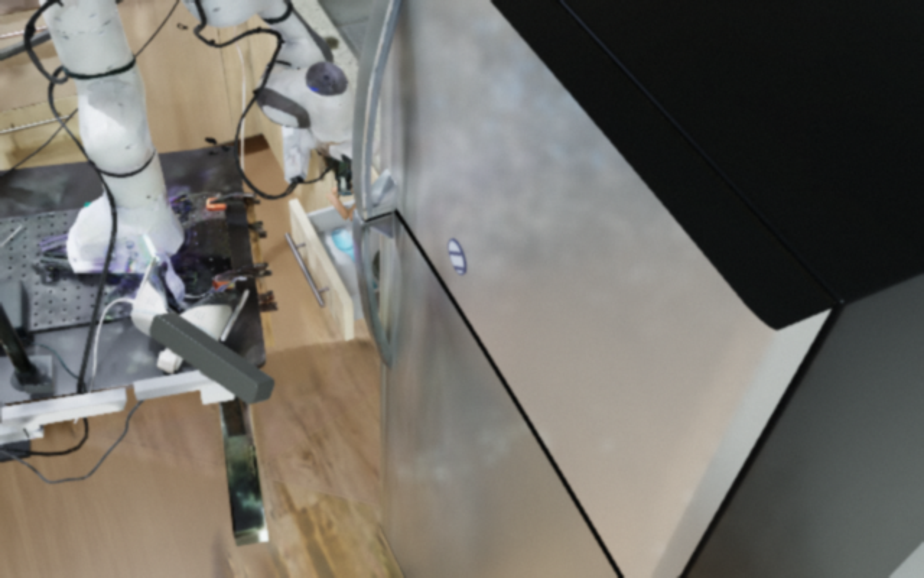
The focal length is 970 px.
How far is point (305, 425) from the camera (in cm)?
257.7
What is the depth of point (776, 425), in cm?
88.2
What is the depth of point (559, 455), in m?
1.181
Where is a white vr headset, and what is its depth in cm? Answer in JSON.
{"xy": [156, 296], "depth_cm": 174.5}
